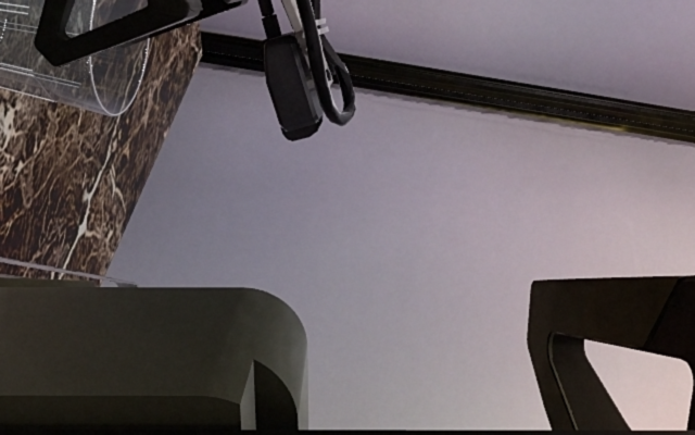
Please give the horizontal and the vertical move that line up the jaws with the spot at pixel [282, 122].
left 0.026 metres and up 0.010 metres
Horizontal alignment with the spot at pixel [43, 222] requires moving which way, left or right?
left
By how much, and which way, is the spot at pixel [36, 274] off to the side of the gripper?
left 0.221 metres
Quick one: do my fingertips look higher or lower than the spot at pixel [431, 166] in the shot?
lower
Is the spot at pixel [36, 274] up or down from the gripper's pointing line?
down
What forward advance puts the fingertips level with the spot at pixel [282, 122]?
approx. 0.221 metres
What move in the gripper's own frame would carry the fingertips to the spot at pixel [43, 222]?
left 0.215 metres, down 0.082 metres and forward 0.355 metres
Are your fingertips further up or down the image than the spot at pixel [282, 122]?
down
